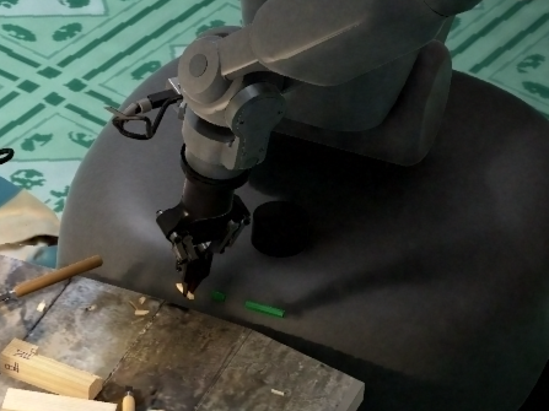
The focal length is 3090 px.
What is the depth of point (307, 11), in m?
2.776
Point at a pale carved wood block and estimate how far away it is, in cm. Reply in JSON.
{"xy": [53, 377], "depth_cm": 304.7}
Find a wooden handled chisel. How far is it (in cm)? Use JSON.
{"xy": [59, 277], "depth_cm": 319.0}
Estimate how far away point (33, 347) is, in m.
3.074
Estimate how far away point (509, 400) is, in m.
3.327
